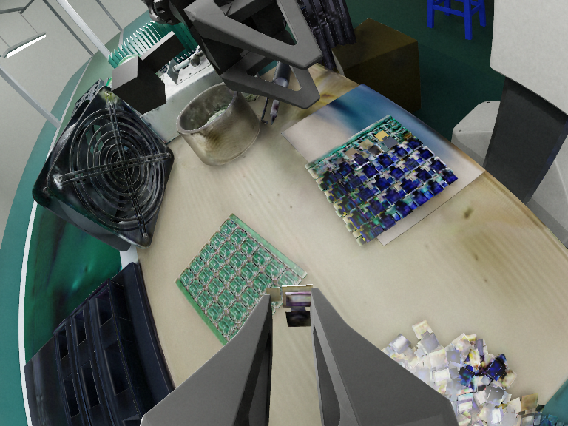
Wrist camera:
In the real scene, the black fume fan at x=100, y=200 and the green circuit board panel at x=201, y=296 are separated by 17 cm, point to point.
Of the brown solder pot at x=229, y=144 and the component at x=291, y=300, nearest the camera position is the component.
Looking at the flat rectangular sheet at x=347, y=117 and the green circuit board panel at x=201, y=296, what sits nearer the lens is the green circuit board panel.
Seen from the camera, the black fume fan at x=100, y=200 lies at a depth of 28 cm.
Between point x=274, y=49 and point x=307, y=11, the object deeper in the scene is point x=307, y=11.
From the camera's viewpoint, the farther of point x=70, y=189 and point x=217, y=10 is point x=70, y=189.
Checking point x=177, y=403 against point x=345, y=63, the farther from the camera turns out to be point x=345, y=63.
